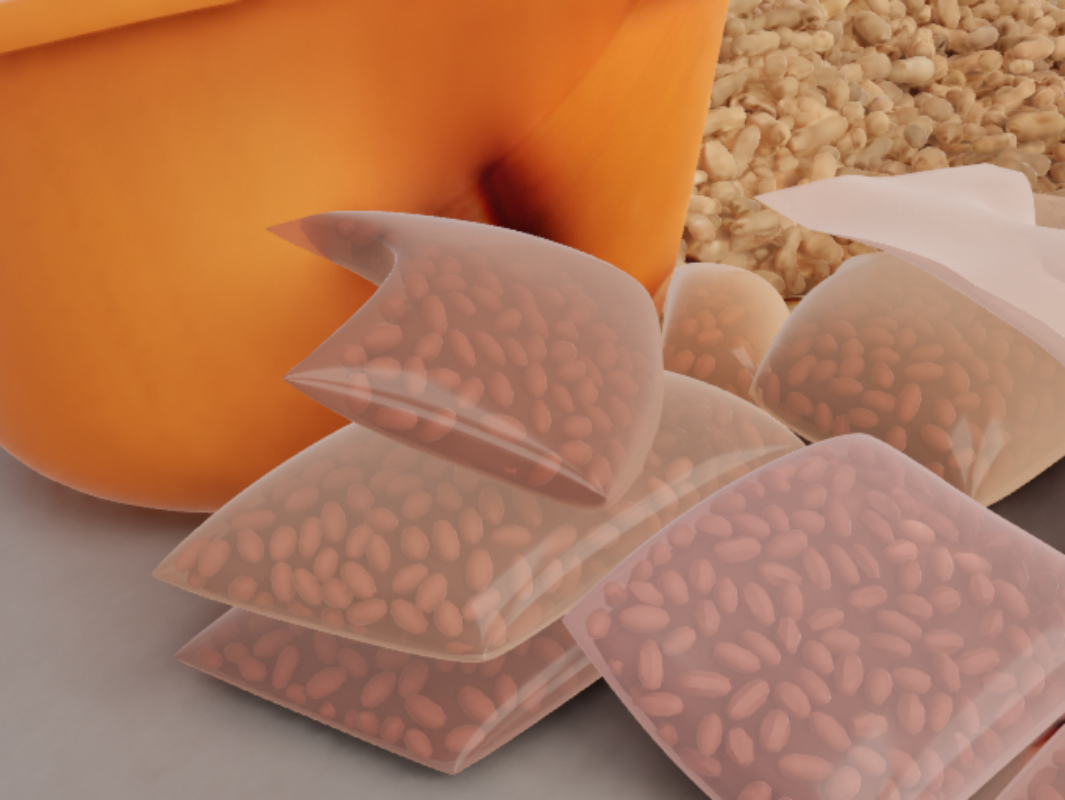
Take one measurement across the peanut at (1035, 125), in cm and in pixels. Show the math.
True span ≈ 3.3 cm
Opposite edges: (1005, 128), (1064, 123)
Apparent span = √((1064 - 1005)² + (128 - 123)²) = 59 px
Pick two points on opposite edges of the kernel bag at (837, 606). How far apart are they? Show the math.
True span ≈ 11.7 cm
Opposite edges: (729, 484), (990, 778)
Apparent span = √((990 - 729)² + (778 - 484)²) = 393 px
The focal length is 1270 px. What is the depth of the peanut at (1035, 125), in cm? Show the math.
Distance = focal length × true span / apparent span = 1270 × 3.3 / 59 = 71.0 cm
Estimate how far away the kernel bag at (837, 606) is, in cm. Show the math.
Distance = focal length × true span / apparent span = 1270 × 11.7 / 393 = 37.8 cm
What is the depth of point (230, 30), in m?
0.419
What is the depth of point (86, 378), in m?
0.500
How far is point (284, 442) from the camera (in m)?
0.508
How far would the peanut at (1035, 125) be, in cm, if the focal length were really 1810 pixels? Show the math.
Distance = focal length × true span / apparent span = 1810 × 3.3 / 59 = 101.2 cm
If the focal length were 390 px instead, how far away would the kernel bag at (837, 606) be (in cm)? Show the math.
Distance = focal length × true span / apparent span = 390 × 11.7 / 393 = 11.6 cm
